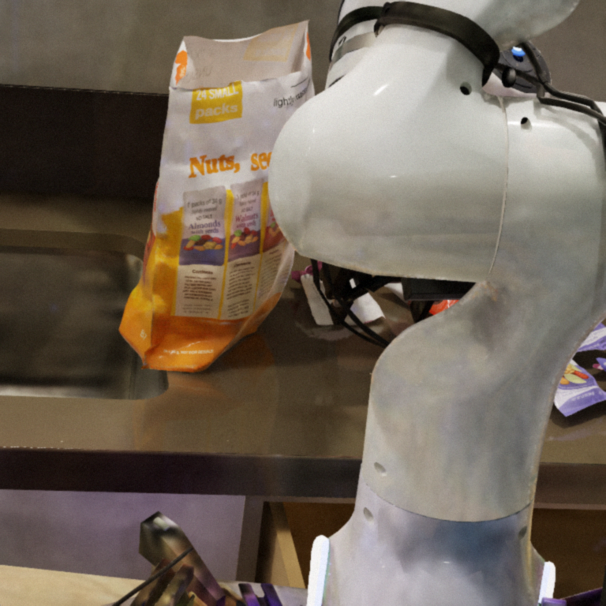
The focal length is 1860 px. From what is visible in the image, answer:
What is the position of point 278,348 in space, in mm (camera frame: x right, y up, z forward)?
(-23, -42, 1727)

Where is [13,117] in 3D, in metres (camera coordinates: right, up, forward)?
(-0.315, 0.203, 2.028)

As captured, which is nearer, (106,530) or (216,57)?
(106,530)

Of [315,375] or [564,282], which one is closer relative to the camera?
[564,282]

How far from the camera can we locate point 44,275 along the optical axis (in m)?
1.966

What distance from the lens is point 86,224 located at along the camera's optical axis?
6.462 feet

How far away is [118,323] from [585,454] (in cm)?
61.0

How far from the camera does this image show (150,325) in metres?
1.650

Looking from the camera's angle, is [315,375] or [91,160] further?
[91,160]

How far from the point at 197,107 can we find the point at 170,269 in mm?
150

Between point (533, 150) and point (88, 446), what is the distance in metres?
0.590

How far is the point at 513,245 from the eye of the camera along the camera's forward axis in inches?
41.38

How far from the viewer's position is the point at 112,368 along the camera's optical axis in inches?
79.50

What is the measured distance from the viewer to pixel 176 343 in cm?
165.5

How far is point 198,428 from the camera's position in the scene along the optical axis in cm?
155.9

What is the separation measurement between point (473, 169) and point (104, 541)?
640 millimetres

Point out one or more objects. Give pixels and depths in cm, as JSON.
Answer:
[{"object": "cord", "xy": [120, 602], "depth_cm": 110.5}]

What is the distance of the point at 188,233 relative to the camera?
1602 mm
